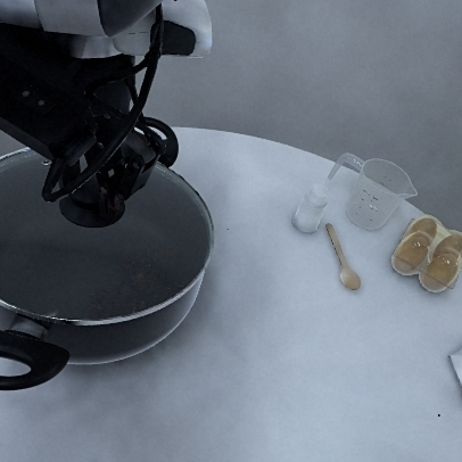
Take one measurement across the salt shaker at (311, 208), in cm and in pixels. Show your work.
True size ≈ 7.9 cm
Endpoints: (300, 232), (324, 185)
Size in the image = sqrt((324 - 300)^2 + (232 - 185)^2) = 53 px
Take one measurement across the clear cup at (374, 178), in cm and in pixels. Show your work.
True size ≈ 9.4 cm
Endpoints: (347, 203), (392, 162)
Size in the image = sqrt((392 - 347)^2 + (203 - 162)^2) = 61 px
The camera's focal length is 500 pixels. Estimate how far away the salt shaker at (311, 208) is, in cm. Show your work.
Depth = focal length * true size / size in the image = 500 * 7.9 / 53 = 74.5 cm
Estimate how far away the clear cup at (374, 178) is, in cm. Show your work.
Depth = focal length * true size / size in the image = 500 * 9.4 / 61 = 77.0 cm
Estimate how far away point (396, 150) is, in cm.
107.1
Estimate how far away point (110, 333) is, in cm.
46.4
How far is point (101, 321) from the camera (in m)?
0.431
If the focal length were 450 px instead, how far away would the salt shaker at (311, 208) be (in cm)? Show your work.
Depth = focal length * true size / size in the image = 450 * 7.9 / 53 = 67.1 cm
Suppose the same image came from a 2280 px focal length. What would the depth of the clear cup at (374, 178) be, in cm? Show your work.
Depth = focal length * true size / size in the image = 2280 * 9.4 / 61 = 351.3 cm
